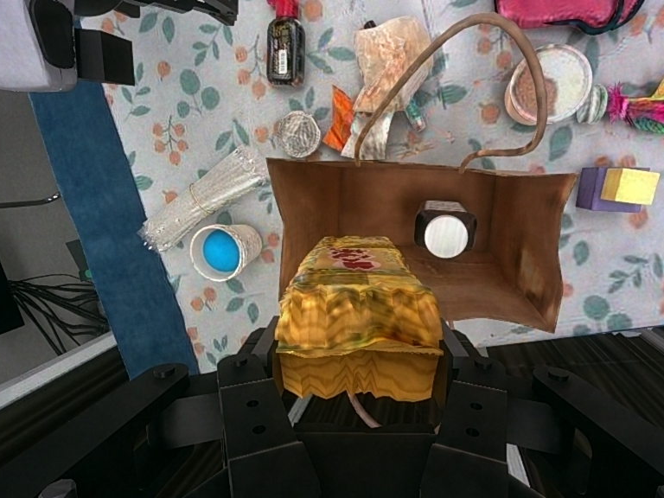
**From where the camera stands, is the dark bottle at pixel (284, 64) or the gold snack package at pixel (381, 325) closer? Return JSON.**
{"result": "gold snack package"}

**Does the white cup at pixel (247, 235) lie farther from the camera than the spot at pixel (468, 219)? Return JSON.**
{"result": true}

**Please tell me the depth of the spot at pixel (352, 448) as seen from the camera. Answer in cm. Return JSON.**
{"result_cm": 7.4}

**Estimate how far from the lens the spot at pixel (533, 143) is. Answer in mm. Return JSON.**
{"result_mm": 142}

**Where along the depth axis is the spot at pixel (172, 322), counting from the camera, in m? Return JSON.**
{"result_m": 0.632}

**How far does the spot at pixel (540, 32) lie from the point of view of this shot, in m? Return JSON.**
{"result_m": 0.425}

